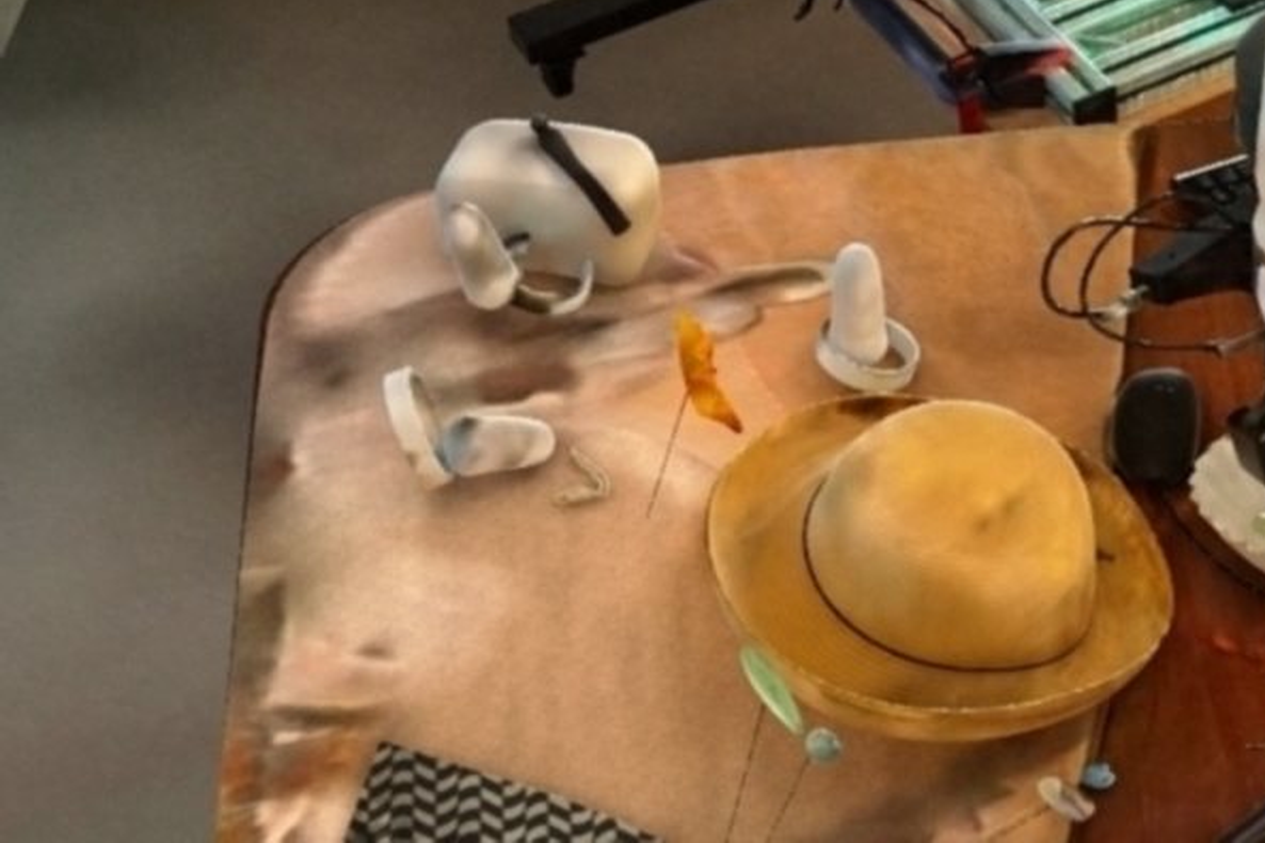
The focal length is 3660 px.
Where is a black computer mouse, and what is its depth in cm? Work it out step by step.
Location: (1153, 421)
Edge pixels: (1111, 428), (1198, 428)
Span in the image = 1198 - 1111 = 87 px
True span: about 6.0 cm
Depth = focal length * true span / span in the image = 3660 * 6.0 / 87 = 252.4 cm
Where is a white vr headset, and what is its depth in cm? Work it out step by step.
Location: (574, 167)
Edge pixels: (439, 176), (660, 214)
Span in the image = sqrt((660 - 439)^2 + (214 - 176)^2) = 224 px
True span: about 16.6 cm
Depth = focal length * true span / span in the image = 3660 * 16.6 / 224 = 271.2 cm
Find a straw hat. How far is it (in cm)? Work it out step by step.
Location: (965, 637)
Edge pixels: (710, 566), (1166, 566)
Span in the image = 1166 - 710 = 456 px
True span: about 29.9 cm
Depth = focal length * true span / span in the image = 3660 * 29.9 / 456 = 240.0 cm
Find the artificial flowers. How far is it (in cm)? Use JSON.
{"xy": [698, 385], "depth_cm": 232.6}
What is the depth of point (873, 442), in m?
2.348
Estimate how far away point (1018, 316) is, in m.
2.653
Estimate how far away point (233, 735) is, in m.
2.378
